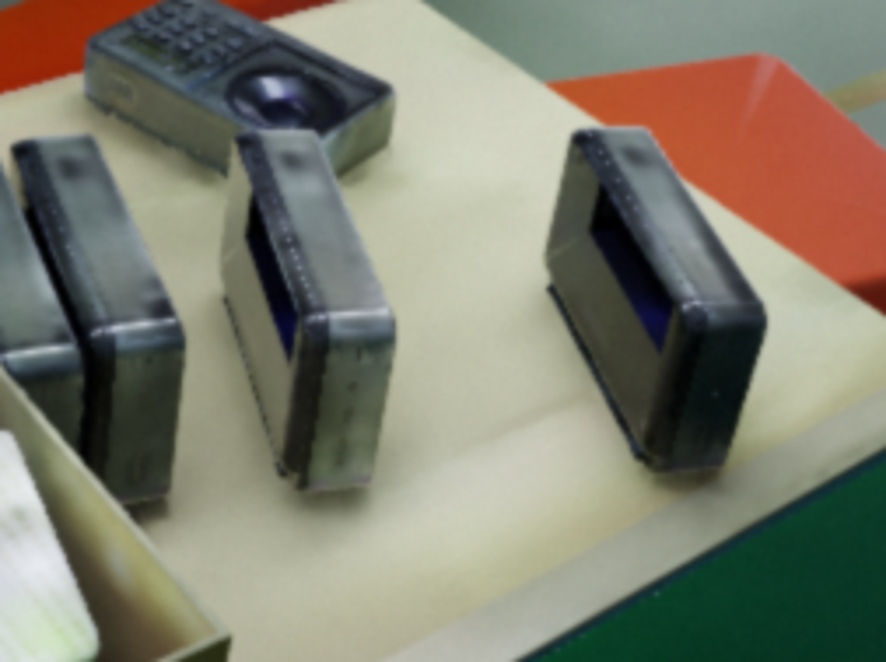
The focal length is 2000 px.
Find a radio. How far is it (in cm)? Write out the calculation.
Location: (316, 432)
Endpoints: (254, 129), (363, 486)
Apparent size = sqrt((363 - 254)^2 + (486 - 129)^2) = 373 px
Physical size ≈ 12.4 cm
Depth = focal length * physical size / apparent size = 2000 * 12.4 / 373 = 66.5 cm
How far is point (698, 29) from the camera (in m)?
2.570
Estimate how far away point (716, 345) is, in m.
0.621
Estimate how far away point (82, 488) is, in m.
0.506
